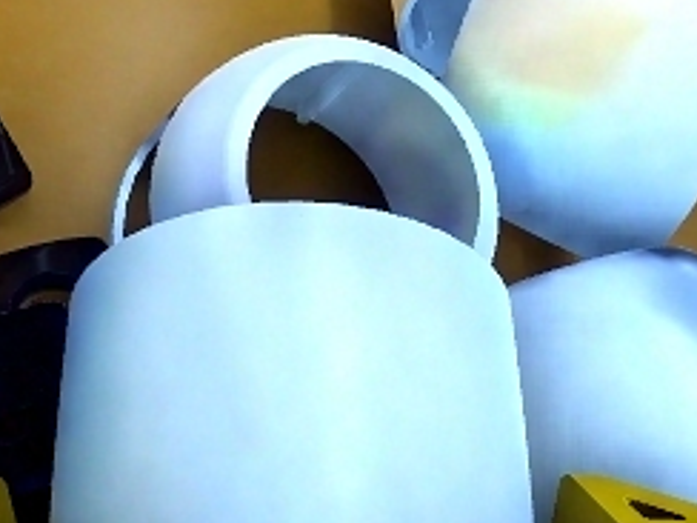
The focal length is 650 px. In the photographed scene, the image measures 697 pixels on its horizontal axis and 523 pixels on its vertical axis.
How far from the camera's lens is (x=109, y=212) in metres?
0.124

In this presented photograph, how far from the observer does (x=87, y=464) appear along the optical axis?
0.068 meters

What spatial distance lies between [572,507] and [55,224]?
9.8 centimetres

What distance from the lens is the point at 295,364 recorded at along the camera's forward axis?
0.216ft

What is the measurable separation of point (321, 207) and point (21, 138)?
0.251ft

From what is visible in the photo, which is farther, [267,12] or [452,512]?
[267,12]

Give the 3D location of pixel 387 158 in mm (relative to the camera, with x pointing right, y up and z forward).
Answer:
(7, 23, 144)

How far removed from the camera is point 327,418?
64 mm

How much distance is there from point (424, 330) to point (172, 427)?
0.094 feet

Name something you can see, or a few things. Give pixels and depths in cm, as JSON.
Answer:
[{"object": "tumbled white housing", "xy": [612, 61], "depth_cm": 11.0}]

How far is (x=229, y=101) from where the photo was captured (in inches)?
3.60

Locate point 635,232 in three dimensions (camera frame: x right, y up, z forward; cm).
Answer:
(4.9, 0.5, 12.1)

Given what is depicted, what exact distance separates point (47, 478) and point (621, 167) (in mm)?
105

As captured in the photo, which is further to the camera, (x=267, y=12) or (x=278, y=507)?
(x=267, y=12)

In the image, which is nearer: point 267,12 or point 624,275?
point 624,275

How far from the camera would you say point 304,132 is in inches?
5.79

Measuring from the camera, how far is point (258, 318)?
0.223ft

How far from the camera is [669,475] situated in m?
0.097
